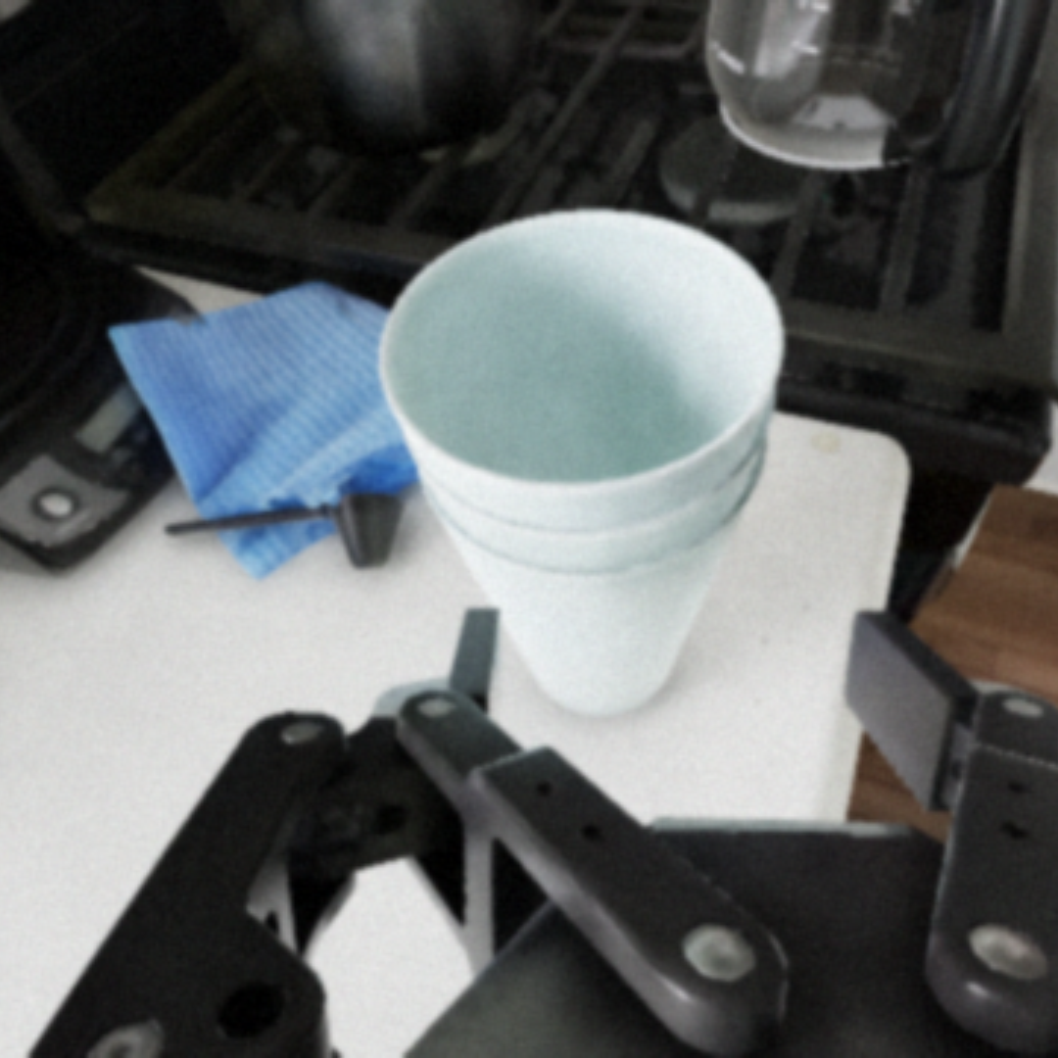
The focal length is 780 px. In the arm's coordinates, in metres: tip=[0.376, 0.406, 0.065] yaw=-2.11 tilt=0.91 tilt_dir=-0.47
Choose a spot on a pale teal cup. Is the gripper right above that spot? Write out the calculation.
Pale teal cup: pixel (645, 624)
Going straight down, the gripper lands at: (651, 794)
Offset right in the picture ≈ -0.002 m
Offset up in the picture ≈ 0.019 m
Picture right, in the arm's axes = (cos(yaw), sin(yaw)) = (cos(-2.11), sin(-2.11)) = (-0.513, -0.858)
Picture up, in the arm's axes = (-sin(yaw), cos(yaw)) = (0.858, -0.513)
Move = offset right · picture right + offset up · picture up = -0.002 · (-0.513, -0.858) + 0.019 · (0.858, -0.513) = (0.017, -0.008) m
New position = tip + move = (0.376, 0.406) + (0.017, -0.008) = (0.393, 0.398) m
Length of the move = √(0.017² + (-0.008)²) = 0.019 m
Lined up (within 0.02 m)? 0.019 < 0.02, so yes
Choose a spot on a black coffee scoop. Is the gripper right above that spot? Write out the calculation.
Black coffee scoop: pixel (357, 521)
Going straight down, the gripper lands at: (651, 794)
Offset right in the picture ≈ -0.111 m
Offset up in the picture ≈ 0.106 m
Picture right, in the arm's axes = (cos(yaw), sin(yaw)) = (cos(-2.11), sin(-2.11)) = (-0.513, -0.858)
Picture up, in the arm's axes = (-sin(yaw), cos(yaw)) = (0.858, -0.513)
Move = offset right · picture right + offset up · picture up = -0.111 · (-0.513, -0.858) + 0.106 · (0.858, -0.513) = (0.148, 0.041) m
New position = tip + move = (0.376, 0.406) + (0.148, 0.041) = (0.524, 0.447) m
Length of the move = √(0.148² + 0.041²) = 0.154 m
Lined up (within 0.02 m)? 0.154 ≥ 0.02, so no
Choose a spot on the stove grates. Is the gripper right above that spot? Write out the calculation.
Stove grates: pixel (1050, 142)
Going straight down, the gripper lands at: (651, 794)
Offset right in the picture ≈ 0.237 m
Offset up in the picture ≈ 0.321 m
Picture right, in the arm's axes = (cos(yaw), sin(yaw)) = (cos(-2.11), sin(-2.11)) = (-0.513, -0.858)
Picture up, in the arm's axes = (-sin(yaw), cos(yaw)) = (0.858, -0.513)
Move = offset right · picture right + offset up · picture up = 0.237 · (-0.513, -0.858) + 0.321 · (0.858, -0.513) = (0.154, -0.368) m
New position = tip + move = (0.376, 0.406) + (0.154, -0.368) = (0.530, 0.038) m
Length of the move = √(0.154² + (-0.368)²) = 0.399 m
Lined up (within 0.02 m)? 0.399 ≥ 0.02, so no
